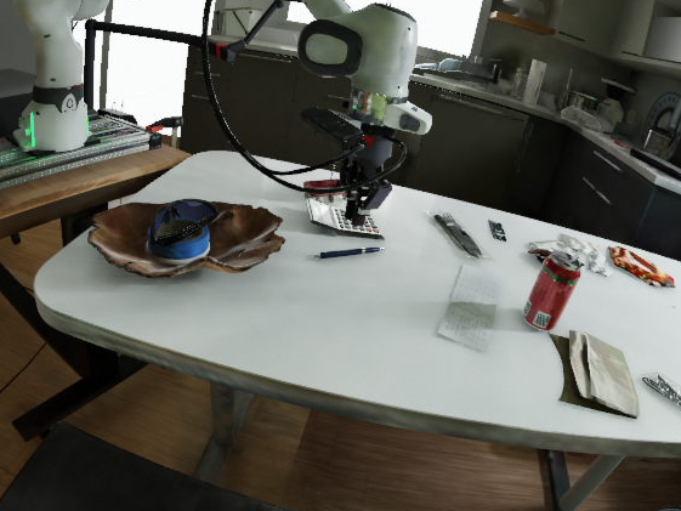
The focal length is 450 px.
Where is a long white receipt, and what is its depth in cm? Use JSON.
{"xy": [477, 327], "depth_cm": 66.1}
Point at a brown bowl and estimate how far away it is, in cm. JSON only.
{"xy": [225, 239], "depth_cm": 72.7}
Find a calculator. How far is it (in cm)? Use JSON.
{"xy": [336, 220], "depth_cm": 87.2}
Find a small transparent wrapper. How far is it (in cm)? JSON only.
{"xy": [656, 385], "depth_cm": 56.9}
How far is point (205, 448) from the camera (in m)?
1.139
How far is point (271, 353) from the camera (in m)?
0.544
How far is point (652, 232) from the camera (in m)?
1.506
